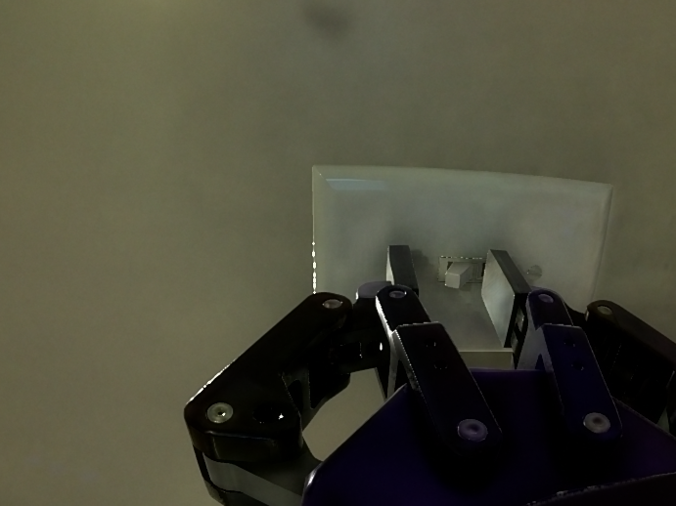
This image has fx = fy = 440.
> Along the viewing direction, how far away is pixel [599, 149]? Give it in m.
Approximately 0.156 m
> Estimate depth: pixel [22, 230]. Give it in m.
Approximately 0.188 m
> What's the depth of pixel [377, 262] in this frame? Give it in m.
Approximately 0.175 m
> What's the camera's distance to pixel [2, 474]? Give it in m.
Approximately 0.266 m
> Is pixel [59, 334] or is pixel [370, 128] the farther one from the camera?
Pixel [59, 334]
